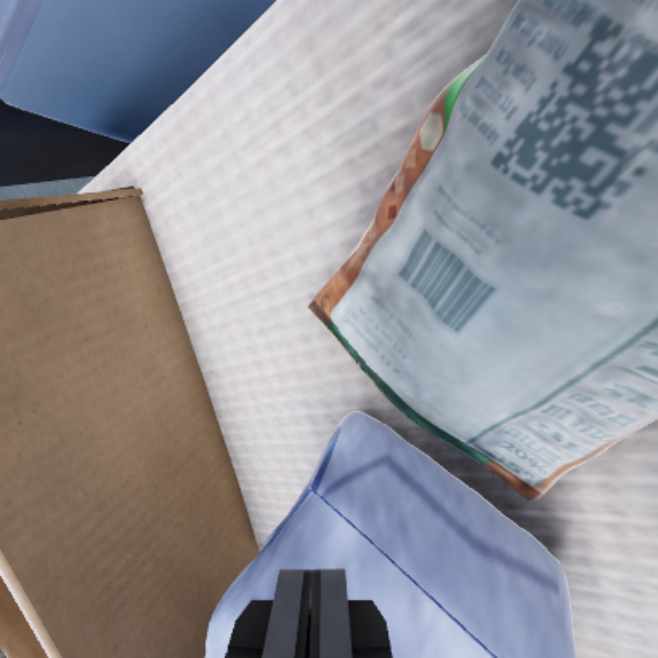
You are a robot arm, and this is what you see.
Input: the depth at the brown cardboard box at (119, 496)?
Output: 181mm, roughly.
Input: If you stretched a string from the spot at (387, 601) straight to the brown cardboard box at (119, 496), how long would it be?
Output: That's roughly 128mm.
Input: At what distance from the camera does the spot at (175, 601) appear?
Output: Approximately 209mm.
